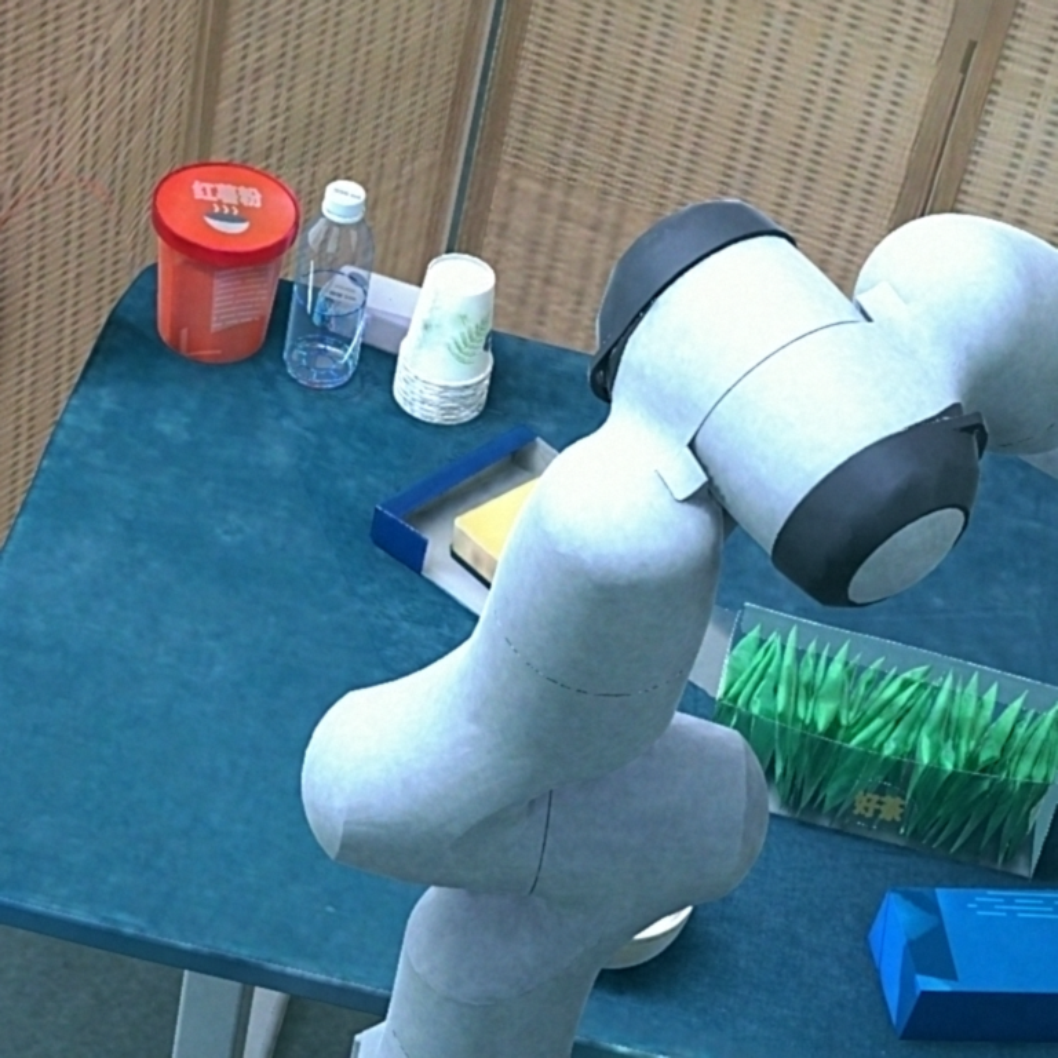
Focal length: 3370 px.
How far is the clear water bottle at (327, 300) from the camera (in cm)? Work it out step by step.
True size: about 5.7 cm
Opposite edges: (292, 295), (365, 306)
Size in the image = sqrt((365 - 292)^2 + (306 - 295)^2) = 74 px
Distance = focal length * true size / size in the image = 3370 * 5.7 / 74 = 259.6 cm
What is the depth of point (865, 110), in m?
3.187
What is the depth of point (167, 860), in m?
2.241
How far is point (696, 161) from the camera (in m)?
3.297
